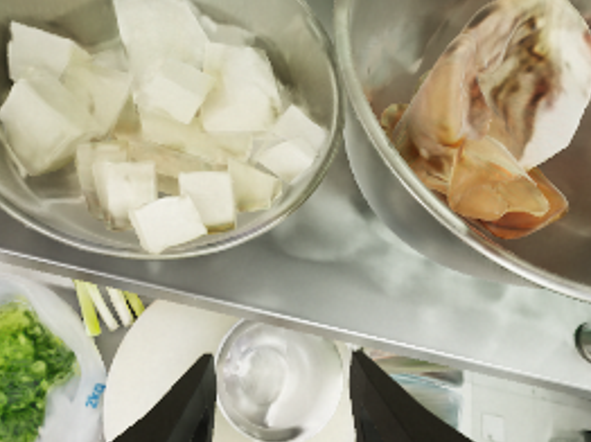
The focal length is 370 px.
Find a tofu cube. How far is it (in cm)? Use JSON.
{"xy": [186, 82], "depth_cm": 17.4}
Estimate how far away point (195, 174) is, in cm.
15.3
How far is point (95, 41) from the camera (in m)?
0.213
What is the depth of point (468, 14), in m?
0.258
